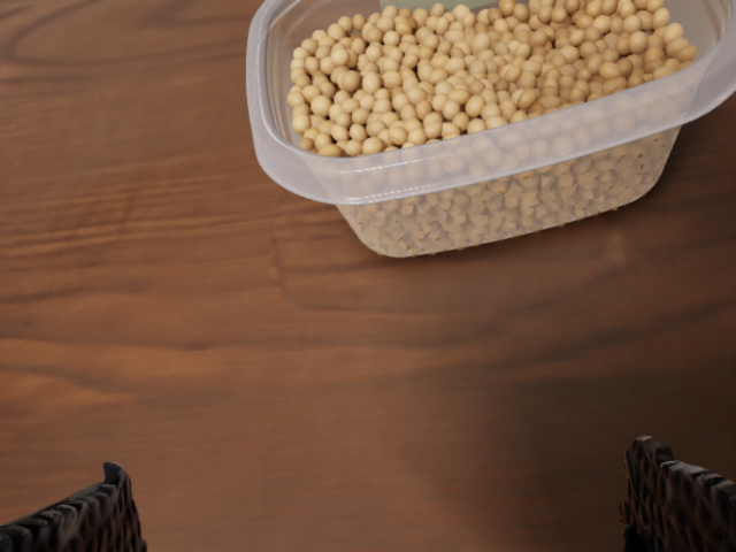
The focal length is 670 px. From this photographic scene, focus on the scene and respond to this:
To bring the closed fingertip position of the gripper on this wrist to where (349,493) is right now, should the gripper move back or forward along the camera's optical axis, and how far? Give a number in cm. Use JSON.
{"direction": "forward", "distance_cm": 12.8}

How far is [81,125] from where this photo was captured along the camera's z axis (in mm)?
363

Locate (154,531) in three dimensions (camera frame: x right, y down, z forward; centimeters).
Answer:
(-7.3, 8.8, 23.0)

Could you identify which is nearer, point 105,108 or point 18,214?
point 18,214

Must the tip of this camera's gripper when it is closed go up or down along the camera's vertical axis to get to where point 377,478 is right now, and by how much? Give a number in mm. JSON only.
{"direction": "down", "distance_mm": 33}

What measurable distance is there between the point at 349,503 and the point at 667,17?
0.199 m

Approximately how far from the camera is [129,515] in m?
0.090

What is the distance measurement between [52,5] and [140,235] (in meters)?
0.232

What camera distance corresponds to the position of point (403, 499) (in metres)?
0.216

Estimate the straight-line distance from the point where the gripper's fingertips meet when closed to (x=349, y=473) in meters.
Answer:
0.136

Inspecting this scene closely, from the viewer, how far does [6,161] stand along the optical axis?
1.187ft

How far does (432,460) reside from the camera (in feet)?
0.724

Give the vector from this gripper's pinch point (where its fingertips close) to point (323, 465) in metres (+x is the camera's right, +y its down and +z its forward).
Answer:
(-0.017, 0.031, 0.135)

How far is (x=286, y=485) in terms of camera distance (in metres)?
0.228

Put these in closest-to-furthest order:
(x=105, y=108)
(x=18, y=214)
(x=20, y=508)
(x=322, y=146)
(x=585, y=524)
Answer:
(x=585, y=524) → (x=322, y=146) → (x=20, y=508) → (x=18, y=214) → (x=105, y=108)

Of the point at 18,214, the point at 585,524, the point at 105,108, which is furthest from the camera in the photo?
the point at 105,108

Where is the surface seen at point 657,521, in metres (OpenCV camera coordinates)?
(0.035, 0.030, 0.081)

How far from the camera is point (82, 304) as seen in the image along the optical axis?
11.57 inches

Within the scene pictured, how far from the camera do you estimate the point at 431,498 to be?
0.214 meters

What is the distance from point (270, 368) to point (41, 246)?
0.473 ft

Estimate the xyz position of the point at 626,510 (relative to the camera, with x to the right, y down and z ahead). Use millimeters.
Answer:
(36, 33, 94)

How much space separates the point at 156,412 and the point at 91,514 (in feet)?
0.616

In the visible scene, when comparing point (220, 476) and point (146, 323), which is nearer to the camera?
point (220, 476)

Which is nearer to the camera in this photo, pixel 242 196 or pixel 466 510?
pixel 466 510

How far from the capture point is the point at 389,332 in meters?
0.250

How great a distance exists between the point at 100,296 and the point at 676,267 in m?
0.234

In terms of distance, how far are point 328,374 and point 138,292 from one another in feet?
0.326
